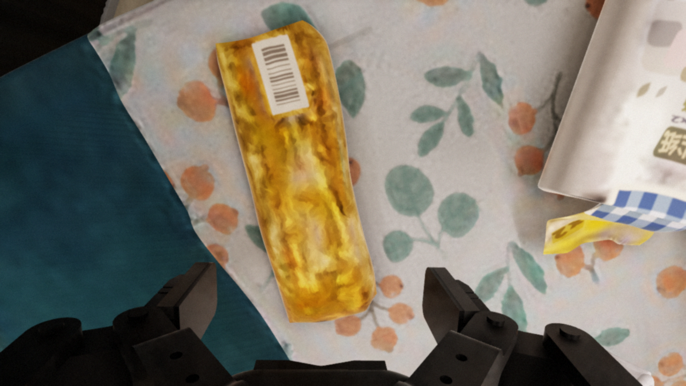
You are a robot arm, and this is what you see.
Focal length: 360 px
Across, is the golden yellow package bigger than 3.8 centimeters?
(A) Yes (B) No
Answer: (A)
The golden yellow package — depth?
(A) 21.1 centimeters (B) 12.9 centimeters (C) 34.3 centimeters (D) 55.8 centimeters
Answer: (A)
